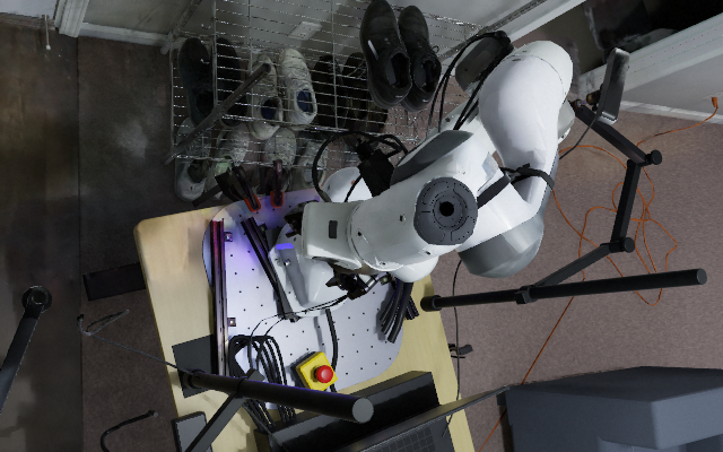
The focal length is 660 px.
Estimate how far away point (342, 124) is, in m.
2.210
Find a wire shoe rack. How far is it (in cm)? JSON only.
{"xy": [177, 151], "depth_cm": 197.1}
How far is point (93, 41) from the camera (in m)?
2.073
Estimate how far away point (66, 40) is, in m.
2.041
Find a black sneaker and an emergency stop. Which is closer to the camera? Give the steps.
Black sneaker: at (377, 27), depth: about 182.5 cm
Emergency stop: at (322, 375), depth: about 138.8 cm
Depths: 138.8 < 182.5
Closer to the camera: emergency stop
